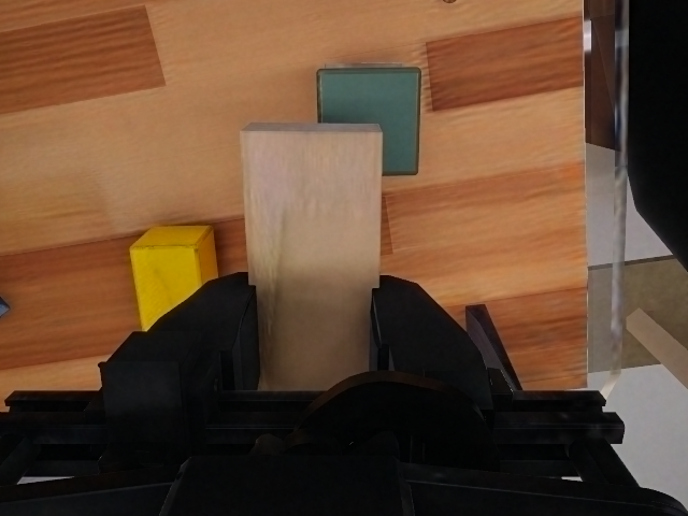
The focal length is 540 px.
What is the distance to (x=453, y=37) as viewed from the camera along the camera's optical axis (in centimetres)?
22.1

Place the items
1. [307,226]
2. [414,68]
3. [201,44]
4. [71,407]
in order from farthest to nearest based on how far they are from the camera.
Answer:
[201,44] → [414,68] → [307,226] → [71,407]

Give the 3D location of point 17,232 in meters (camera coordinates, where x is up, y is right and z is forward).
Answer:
(0.012, -0.151, 0.251)

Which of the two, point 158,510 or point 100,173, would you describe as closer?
point 158,510

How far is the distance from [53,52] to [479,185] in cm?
18.9

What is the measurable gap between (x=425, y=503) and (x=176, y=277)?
0.180m

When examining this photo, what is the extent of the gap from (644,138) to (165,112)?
0.429 metres

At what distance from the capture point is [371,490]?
6.2 cm

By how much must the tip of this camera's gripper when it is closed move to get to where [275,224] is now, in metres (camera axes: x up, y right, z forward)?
(0.021, -0.008, -0.015)

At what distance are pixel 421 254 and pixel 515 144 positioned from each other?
6.3 centimetres

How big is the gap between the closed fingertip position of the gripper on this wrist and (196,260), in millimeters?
109

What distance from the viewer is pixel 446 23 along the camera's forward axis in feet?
0.720

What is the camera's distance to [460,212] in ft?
0.808

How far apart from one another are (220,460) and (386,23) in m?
0.197

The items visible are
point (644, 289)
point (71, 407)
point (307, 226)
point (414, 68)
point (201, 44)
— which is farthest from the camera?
point (644, 289)

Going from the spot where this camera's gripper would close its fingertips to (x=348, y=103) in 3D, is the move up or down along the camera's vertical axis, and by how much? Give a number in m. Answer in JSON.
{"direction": "up", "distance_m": 0.056}

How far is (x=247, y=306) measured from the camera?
0.109m

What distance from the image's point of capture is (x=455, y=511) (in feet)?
0.220

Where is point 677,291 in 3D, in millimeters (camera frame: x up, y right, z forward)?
(-51, 506, 824)

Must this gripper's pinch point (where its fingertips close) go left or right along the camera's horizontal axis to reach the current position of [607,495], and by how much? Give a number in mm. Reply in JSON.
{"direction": "right", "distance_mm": 39}

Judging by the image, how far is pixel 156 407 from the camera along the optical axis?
0.264 feet

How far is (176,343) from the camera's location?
87 millimetres

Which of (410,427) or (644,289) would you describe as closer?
(410,427)

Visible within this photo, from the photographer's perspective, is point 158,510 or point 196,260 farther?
point 196,260

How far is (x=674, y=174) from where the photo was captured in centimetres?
45.0

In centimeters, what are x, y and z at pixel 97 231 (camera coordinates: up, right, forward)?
(1.2, -11.4, 25.1)

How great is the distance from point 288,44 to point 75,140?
10.2cm
